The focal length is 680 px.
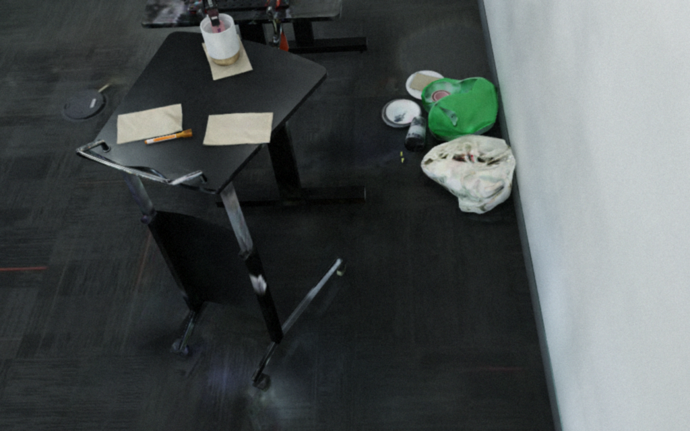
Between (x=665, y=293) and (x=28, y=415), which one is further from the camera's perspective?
(x=28, y=415)

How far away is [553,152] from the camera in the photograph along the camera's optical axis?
1990 millimetres

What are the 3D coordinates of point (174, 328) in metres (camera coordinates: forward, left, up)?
(2.489, 0.625, -0.417)

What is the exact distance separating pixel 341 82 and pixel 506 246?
46.80 inches

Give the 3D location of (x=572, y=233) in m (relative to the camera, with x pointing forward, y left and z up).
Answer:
(1.815, -0.609, -0.048)

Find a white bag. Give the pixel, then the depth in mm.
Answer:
(488,160), 2652 mm

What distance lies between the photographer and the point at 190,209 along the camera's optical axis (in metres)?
2.840

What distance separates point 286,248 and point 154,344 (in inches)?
24.03

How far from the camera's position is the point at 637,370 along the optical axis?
135.4 cm

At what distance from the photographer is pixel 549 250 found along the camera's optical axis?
2.107 m

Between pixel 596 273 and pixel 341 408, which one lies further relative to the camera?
pixel 341 408

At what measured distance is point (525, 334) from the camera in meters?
2.345

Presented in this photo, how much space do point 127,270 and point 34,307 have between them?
0.369 metres

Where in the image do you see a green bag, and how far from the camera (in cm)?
(470, 108), 284.3 cm

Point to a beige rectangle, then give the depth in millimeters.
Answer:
(219, 124), 1699 millimeters

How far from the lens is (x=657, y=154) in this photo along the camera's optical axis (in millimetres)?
1195

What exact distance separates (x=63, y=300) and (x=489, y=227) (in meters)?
1.672

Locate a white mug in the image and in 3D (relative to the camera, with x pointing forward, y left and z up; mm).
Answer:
(222, 44), at (1771, 322, 447)

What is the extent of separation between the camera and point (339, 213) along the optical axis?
9.023 feet

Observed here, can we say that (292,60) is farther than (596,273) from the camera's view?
Yes

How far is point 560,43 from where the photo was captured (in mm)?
1849

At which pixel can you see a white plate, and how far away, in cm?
(403, 115), 305.5 cm
